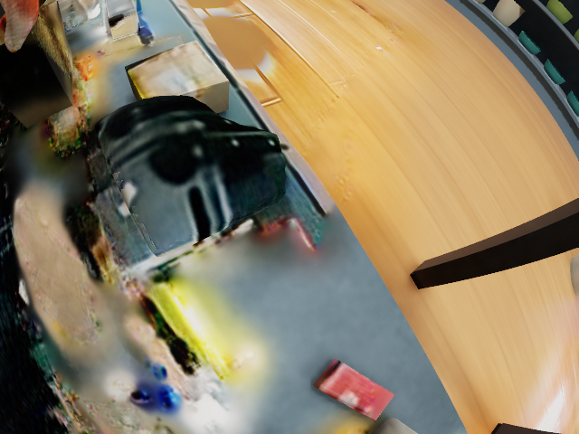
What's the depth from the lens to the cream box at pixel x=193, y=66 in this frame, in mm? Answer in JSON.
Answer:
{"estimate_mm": 270}
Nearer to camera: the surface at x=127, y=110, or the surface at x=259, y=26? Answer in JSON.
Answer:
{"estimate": "surface at x=127, y=110"}
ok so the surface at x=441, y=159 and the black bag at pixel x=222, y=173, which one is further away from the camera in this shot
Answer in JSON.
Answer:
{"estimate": "surface at x=441, y=159"}
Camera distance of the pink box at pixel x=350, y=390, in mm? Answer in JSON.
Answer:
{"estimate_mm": 218}
